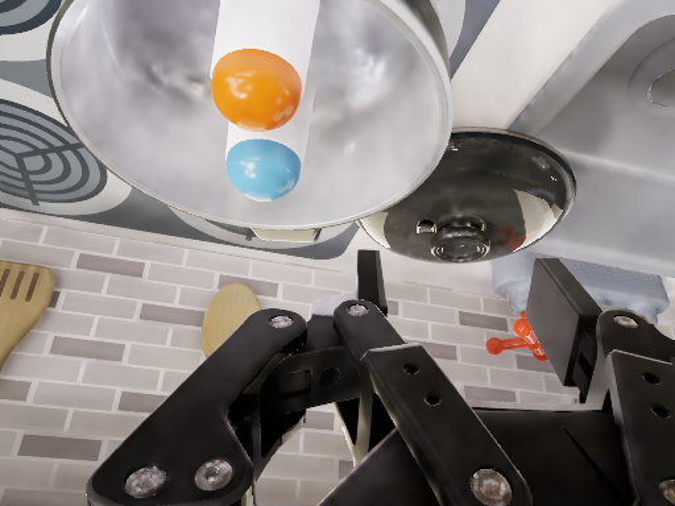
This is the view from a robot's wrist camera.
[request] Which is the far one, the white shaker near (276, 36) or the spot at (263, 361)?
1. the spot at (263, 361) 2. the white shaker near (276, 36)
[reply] 2.
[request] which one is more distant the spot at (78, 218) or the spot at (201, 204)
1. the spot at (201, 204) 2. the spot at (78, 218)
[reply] 2.
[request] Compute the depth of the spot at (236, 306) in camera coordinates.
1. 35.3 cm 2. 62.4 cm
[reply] 1.
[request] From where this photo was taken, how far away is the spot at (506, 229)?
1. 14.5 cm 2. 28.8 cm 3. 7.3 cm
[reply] 2.
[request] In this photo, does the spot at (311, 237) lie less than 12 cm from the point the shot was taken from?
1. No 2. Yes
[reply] 1.
